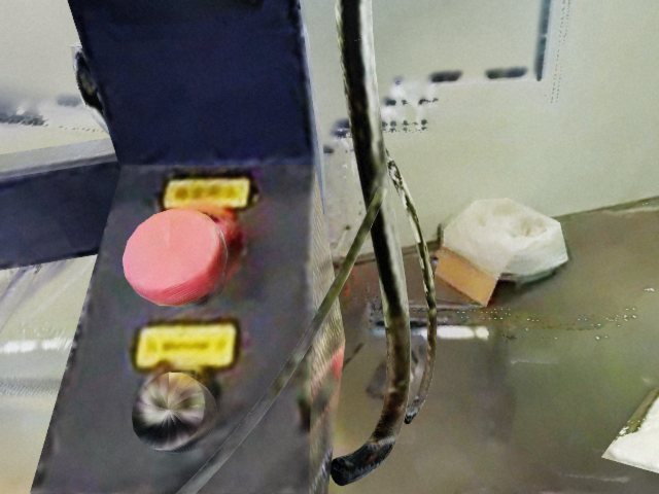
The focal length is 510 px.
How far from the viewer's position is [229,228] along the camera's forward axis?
240 millimetres

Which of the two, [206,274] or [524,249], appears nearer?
[206,274]

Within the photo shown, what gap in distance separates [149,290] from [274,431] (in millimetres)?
72

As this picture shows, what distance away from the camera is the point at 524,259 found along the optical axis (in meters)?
1.546

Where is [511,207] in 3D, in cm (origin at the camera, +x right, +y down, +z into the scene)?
(54.5, -11.9, 153.9)

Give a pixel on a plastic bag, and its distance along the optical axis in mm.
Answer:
[515, 241], 1496 mm

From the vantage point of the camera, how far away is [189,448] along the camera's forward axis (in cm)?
19.3

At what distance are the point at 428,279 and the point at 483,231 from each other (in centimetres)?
128.6

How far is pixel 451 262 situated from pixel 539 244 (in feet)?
0.867

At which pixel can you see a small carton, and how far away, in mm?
(453, 286), 1493 mm

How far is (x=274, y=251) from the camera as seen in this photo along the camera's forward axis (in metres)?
0.234

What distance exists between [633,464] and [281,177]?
1097 mm

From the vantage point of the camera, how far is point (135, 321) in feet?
0.729

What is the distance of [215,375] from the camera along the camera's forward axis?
0.210m

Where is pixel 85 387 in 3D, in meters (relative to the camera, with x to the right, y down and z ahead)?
(-0.100, 0.058, 0.212)

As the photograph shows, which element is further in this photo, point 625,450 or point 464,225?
point 464,225

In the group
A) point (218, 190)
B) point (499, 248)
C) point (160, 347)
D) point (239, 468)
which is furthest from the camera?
point (499, 248)

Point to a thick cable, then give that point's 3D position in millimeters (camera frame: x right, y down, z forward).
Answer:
(375, 160), at (17, -33, 195)

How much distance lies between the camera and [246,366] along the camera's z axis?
0.690 feet

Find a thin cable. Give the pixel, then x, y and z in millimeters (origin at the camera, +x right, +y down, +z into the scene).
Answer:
(301, 348), at (-10, 34, 174)

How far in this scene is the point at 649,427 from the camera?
1080 mm
